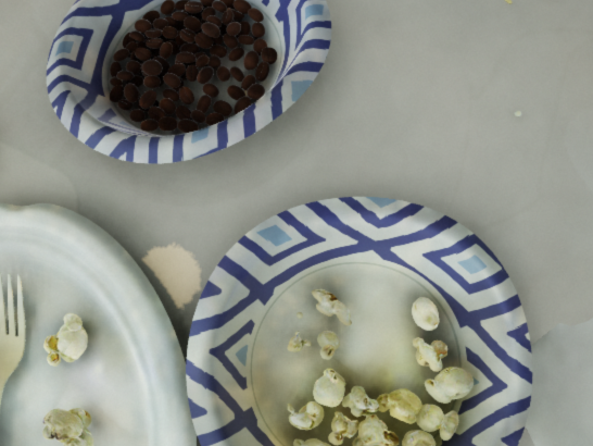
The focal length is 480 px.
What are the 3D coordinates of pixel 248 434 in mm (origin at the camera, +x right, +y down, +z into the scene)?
(-21, 88, 185)

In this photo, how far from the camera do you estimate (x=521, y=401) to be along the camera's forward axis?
178mm

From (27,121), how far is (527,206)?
28.9cm

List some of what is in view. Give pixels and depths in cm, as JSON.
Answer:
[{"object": "popcorn", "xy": [74, 341], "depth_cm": 20.5}]

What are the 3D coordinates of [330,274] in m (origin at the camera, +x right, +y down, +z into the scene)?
(0.016, 0.024, 0.224)

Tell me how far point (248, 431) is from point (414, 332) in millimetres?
91

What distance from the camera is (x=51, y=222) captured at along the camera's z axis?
213 millimetres

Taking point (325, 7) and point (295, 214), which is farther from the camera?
point (325, 7)

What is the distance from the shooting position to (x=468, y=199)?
0.238 m

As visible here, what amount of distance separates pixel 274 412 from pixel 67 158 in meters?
0.175

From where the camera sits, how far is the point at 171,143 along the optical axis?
8.12 inches

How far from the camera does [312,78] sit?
218 mm

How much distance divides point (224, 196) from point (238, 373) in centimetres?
8.8

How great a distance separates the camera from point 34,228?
21.4cm

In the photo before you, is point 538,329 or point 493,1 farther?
point 493,1

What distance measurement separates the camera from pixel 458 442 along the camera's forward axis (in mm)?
189

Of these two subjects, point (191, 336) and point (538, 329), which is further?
point (538, 329)

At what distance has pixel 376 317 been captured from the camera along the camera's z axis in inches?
8.68
